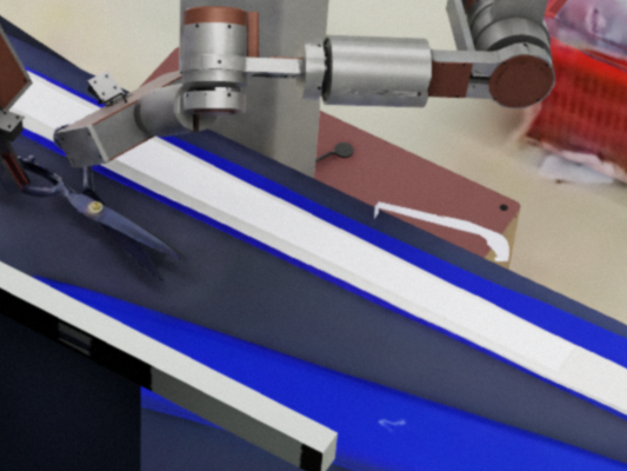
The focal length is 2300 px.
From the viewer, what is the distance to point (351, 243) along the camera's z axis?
258.6 cm

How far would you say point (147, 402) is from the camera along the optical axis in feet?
7.94

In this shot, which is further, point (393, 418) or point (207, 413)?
point (393, 418)

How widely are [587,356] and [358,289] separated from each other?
0.26m

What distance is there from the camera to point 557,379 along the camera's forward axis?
8.118 feet

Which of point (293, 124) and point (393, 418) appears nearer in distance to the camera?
point (393, 418)

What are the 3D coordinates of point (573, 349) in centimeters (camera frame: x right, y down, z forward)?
(28.3, 12.4, 250.4)

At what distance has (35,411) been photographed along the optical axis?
176.5 cm

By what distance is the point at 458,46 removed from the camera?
245.0cm

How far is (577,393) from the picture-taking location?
2.47 meters

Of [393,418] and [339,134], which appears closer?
[393,418]

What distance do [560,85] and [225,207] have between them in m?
1.16

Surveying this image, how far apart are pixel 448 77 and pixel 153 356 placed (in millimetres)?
851

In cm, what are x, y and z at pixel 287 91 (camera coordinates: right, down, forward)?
(-3.2, -17.8, 284.6)

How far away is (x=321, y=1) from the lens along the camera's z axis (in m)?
2.82

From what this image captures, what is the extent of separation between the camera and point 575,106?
3.66m

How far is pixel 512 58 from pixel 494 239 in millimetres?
254
